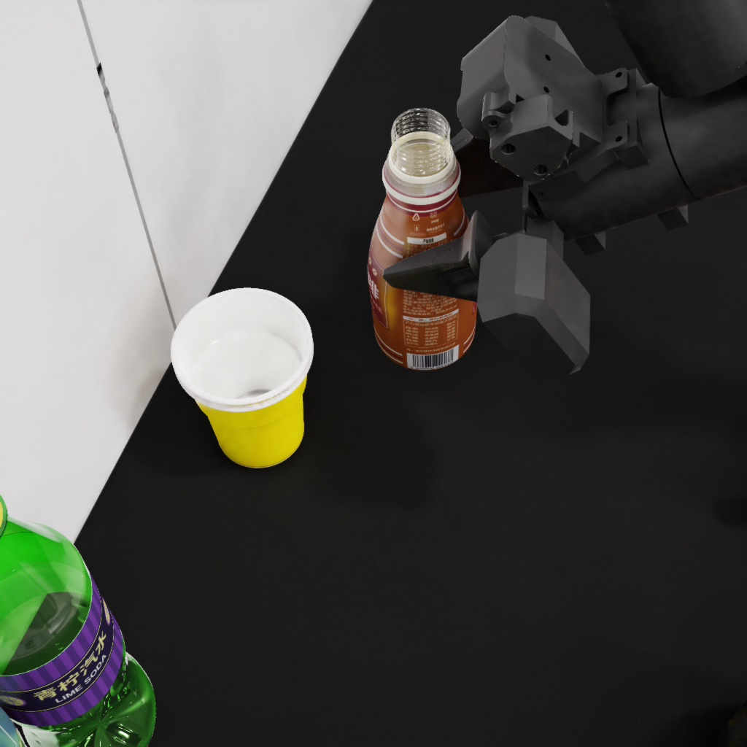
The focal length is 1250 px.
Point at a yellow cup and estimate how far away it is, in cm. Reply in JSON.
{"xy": [221, 337], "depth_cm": 69.3}
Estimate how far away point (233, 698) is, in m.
0.639
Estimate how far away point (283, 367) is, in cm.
71.1
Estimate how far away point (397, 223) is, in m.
0.611
